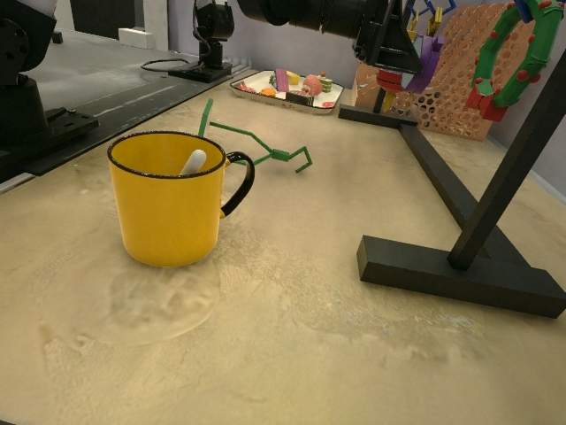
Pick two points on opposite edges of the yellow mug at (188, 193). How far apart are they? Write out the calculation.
True size: about 12.1 cm
Edges: (116, 206), (253, 182)
Apparent size = sqrt((253 - 116)^2 + (206 - 182)^2) = 139 px
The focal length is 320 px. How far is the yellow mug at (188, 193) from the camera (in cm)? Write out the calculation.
Distance = focal length * true size / apparent size = 320 * 12.1 / 139 = 27.9 cm
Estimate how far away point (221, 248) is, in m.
0.302
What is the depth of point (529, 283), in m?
0.287
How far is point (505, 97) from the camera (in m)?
0.261
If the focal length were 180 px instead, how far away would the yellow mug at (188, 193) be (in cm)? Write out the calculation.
Distance = focal length * true size / apparent size = 180 * 12.1 / 139 = 15.7 cm
